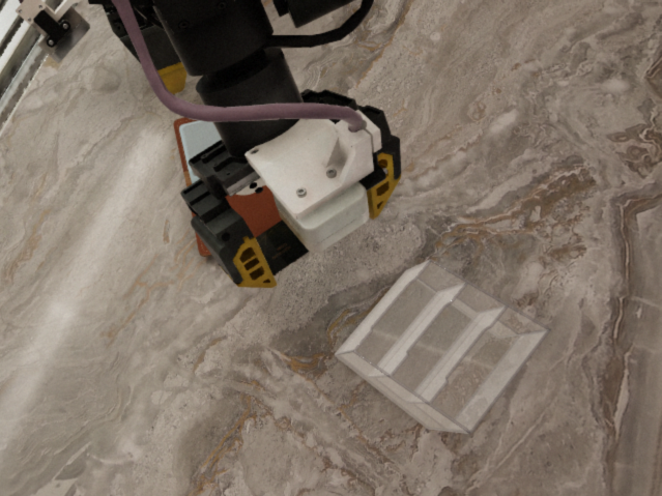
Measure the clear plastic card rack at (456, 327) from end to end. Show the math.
Physical size ~ 10.8 cm
Endpoints: (395, 403), (483, 289)
Apparent size = sqrt((483 - 395)**2 + (403 - 289)**2) = 144 px
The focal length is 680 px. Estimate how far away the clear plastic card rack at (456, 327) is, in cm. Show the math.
Distance from the camera = focal length * physical size / apparent size = 680 * 10.8 / 144 = 51.0 cm
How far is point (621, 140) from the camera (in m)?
0.600
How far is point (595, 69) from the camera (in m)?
0.629
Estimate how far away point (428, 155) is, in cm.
60.8
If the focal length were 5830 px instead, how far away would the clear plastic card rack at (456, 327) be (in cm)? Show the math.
Distance from the camera = focal length * physical size / apparent size = 5830 * 10.8 / 144 = 437.3 cm
